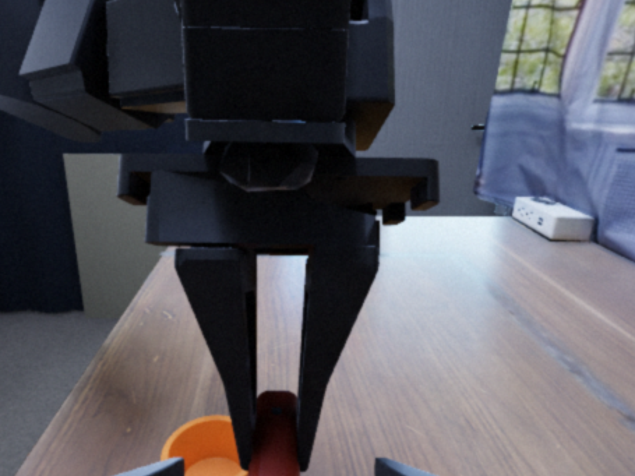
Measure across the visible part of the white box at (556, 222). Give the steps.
True size ≈ 14.7 cm
Opposite edges: (513, 206), (590, 235)
Apparent size = √((590 − 513)² + (235 − 206)²) = 82 px
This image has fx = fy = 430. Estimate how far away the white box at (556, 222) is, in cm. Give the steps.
Depth = focal length × true size ÷ apparent size = 430 × 14.7 ÷ 82 = 77.1 cm
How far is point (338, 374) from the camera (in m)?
0.40
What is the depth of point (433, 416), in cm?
35.3
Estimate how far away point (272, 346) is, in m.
0.44
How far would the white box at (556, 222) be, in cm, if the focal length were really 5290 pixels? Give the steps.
Depth = focal length × true size ÷ apparent size = 5290 × 14.7 ÷ 82 = 948.3 cm
